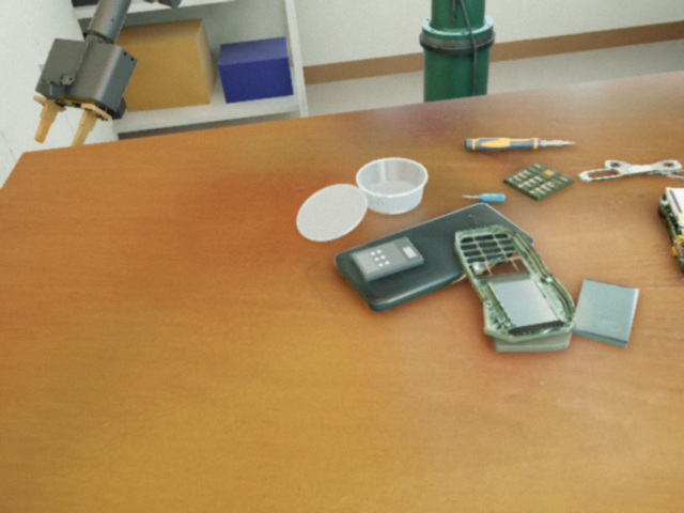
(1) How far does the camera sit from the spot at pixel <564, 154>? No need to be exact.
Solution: 26 inches.
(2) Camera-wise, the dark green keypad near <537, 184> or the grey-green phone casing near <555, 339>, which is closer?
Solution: The grey-green phone casing.
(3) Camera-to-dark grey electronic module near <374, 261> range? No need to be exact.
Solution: 21 inches.
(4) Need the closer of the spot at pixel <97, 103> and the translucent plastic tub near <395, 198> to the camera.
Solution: The translucent plastic tub near <395, 198>.
